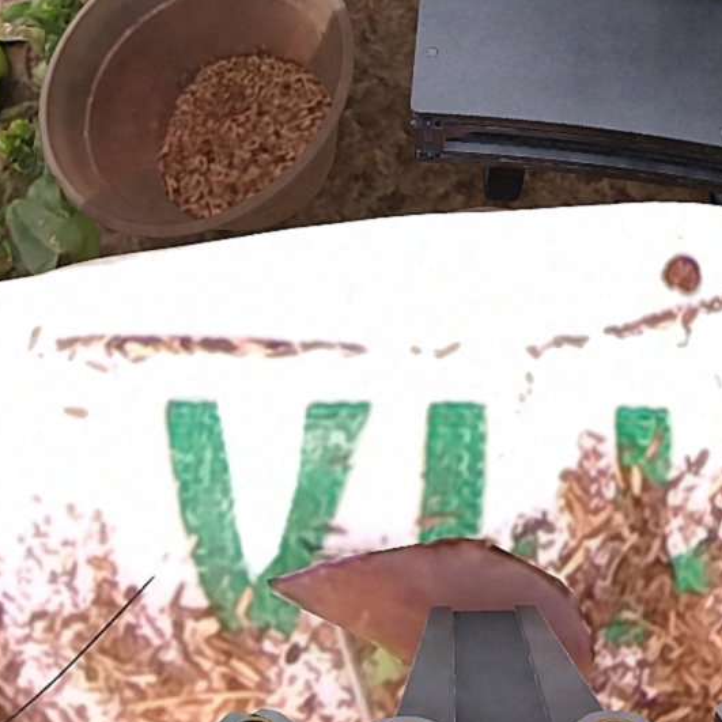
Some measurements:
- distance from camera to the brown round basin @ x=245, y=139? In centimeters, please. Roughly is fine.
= 92
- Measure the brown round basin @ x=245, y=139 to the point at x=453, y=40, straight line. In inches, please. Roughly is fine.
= 18
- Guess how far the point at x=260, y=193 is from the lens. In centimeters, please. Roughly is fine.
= 68
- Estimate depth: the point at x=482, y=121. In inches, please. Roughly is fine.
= 21
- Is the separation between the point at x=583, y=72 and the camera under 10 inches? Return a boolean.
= false
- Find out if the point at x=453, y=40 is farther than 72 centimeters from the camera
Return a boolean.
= false
